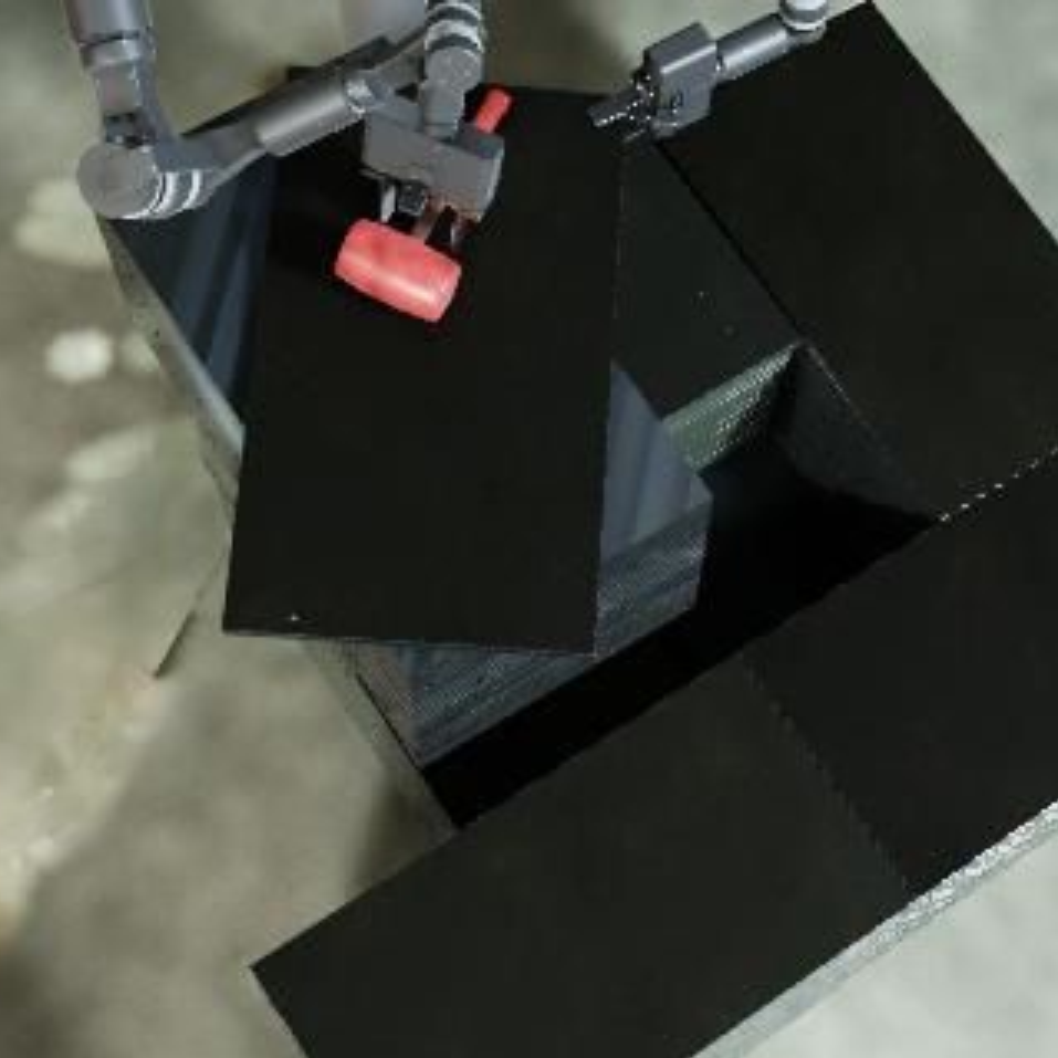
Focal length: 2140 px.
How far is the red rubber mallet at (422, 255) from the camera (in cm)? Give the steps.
Actual span: about 12.5 cm
Edges: (356, 222), (460, 274)
Span in pixels = sqrt((460 - 356)^2 + (274 - 222)^2) = 116 px
Depth = focal length * actual span / span in pixels = 2140 * 12.5 / 116 = 230.6 cm
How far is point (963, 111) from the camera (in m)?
3.632
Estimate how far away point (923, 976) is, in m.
3.146
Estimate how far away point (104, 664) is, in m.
3.159
